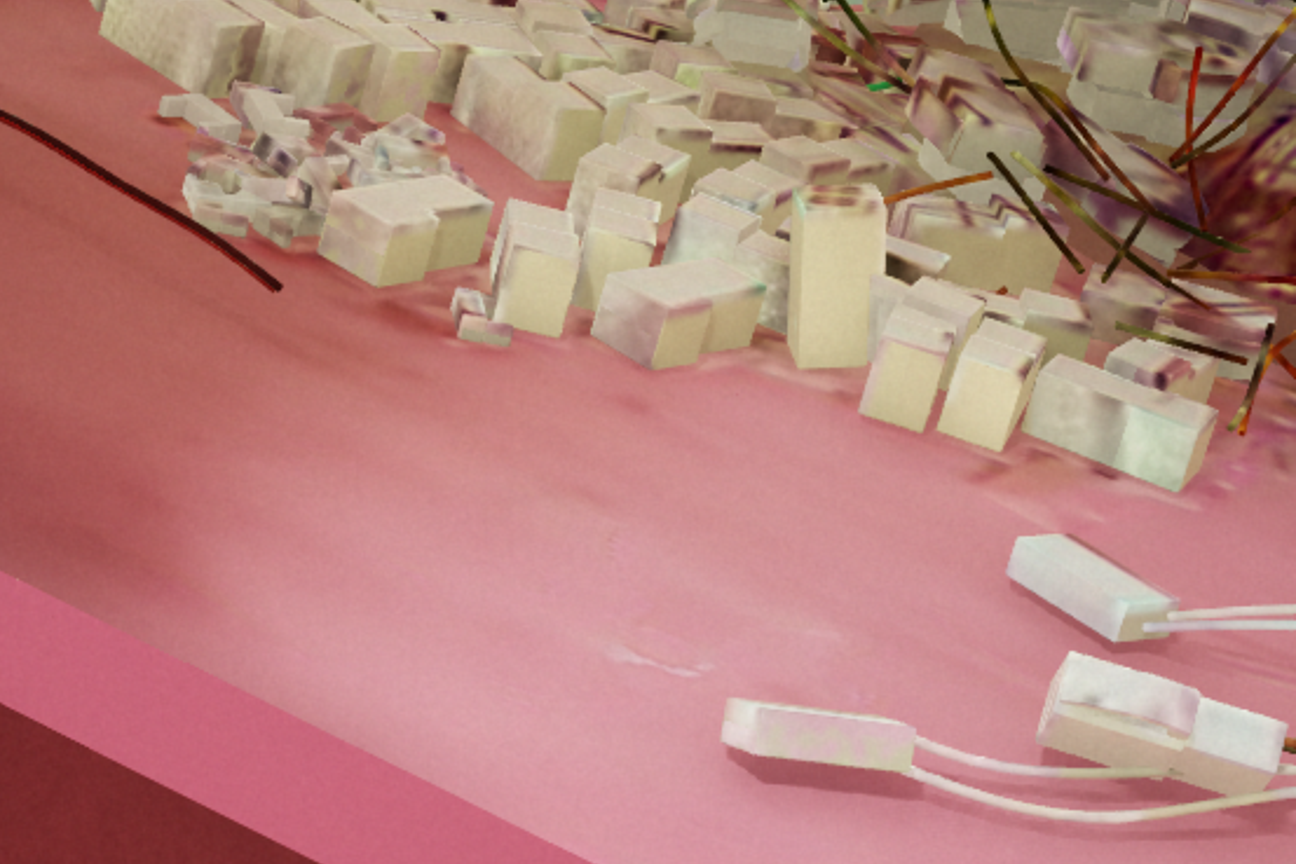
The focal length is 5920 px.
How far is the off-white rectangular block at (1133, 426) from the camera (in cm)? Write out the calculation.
Actual size ≈ 2.6 cm
Edges: (1033, 389), (1204, 453)
Size in pixels = sqrt((1204 - 1033)^2 + (453 - 389)^2) = 183 px
Distance = focal length * actual size / size in pixels = 5920 * 2.6 / 183 = 84.1 cm
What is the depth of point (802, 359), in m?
0.836
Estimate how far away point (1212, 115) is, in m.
0.894
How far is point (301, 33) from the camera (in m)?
0.876
